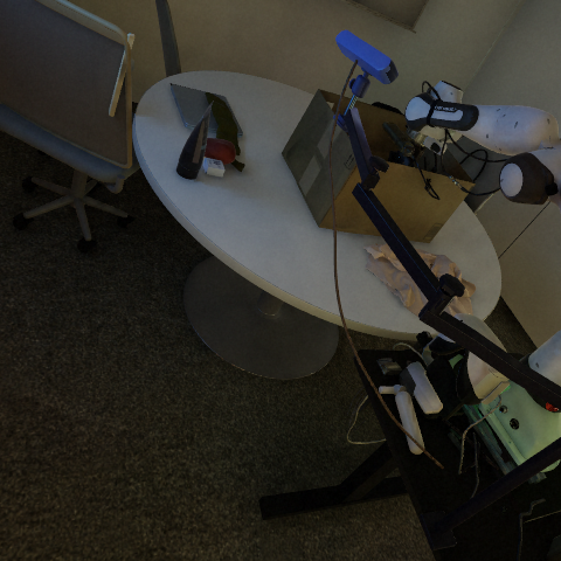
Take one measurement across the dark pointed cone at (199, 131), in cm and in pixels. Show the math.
Physical span ≈ 17.9 cm
Edges: (187, 169), (209, 105)
Span in pixels = √((209 − 187)² + (169 − 105)²) = 68 px
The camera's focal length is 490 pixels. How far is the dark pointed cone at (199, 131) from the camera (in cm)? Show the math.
Distance = focal length × physical span / span in pixels = 490 × 17.9 / 68 = 129.0 cm
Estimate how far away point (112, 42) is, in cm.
123.8
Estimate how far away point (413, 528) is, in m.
1.739
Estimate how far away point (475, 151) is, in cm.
231.4
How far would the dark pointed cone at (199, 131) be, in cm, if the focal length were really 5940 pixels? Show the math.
Distance = focal length × physical span / span in pixels = 5940 × 17.9 / 68 = 1563.6 cm
